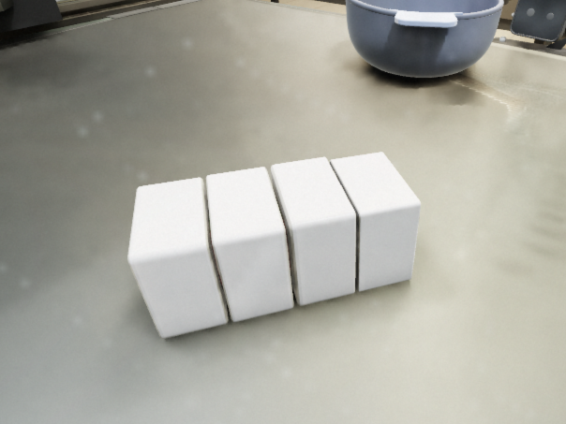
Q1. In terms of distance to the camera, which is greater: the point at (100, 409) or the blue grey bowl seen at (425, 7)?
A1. It's the blue grey bowl seen at (425, 7).

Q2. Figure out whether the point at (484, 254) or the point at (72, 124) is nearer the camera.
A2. The nearer one is the point at (484, 254).

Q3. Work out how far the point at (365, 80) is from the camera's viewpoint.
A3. Maybe 32.1 centimeters.

